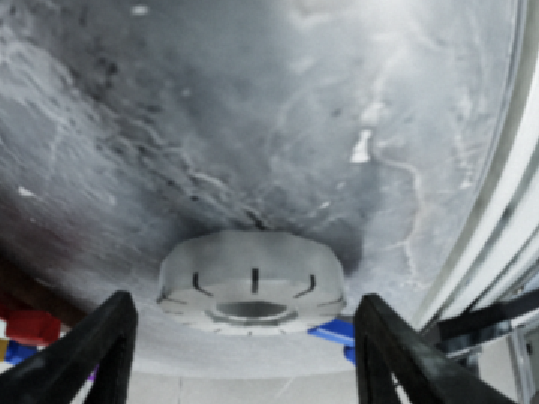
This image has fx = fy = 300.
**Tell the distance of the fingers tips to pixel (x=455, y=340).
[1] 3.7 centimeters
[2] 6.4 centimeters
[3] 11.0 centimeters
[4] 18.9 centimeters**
4

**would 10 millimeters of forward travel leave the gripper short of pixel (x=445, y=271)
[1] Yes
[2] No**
1

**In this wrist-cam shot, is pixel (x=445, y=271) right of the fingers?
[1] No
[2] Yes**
2

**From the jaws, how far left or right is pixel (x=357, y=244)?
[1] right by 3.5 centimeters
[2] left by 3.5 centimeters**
1

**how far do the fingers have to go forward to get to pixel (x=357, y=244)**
0.7 centimeters

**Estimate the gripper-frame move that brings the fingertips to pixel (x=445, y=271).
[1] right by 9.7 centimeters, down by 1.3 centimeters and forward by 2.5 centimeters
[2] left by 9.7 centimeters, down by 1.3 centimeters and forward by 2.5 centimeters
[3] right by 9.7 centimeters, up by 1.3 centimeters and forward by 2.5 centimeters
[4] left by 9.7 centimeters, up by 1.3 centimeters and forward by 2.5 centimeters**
1

